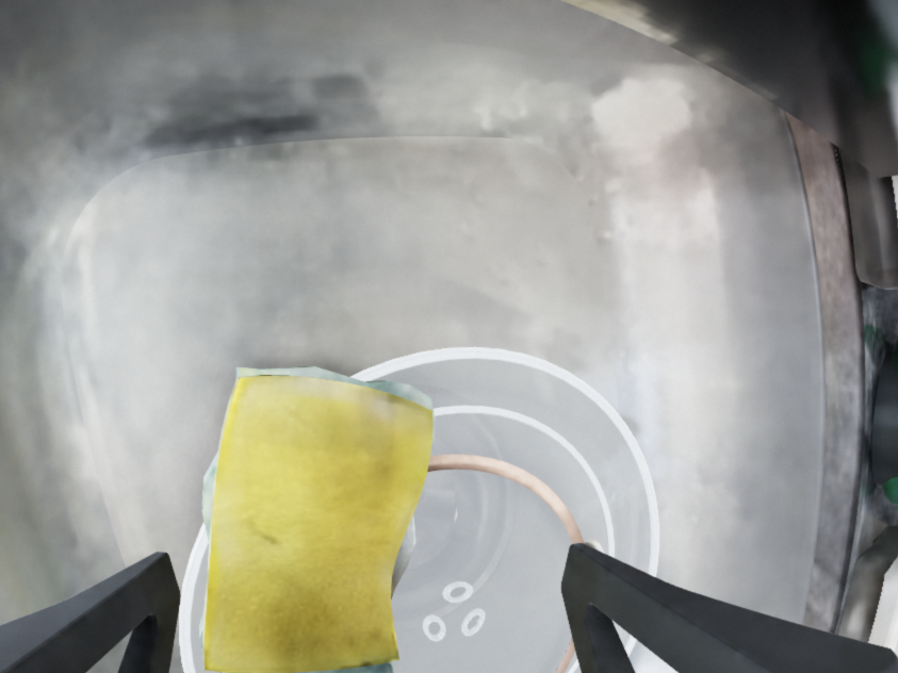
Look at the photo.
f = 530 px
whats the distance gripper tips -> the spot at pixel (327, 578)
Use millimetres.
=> around 69 mm
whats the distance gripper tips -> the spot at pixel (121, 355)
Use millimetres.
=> around 126 mm
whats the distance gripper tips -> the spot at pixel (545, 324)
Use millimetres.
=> around 166 mm
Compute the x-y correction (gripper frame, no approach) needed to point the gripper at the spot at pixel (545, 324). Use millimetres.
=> right: 84 mm, then up: 19 mm
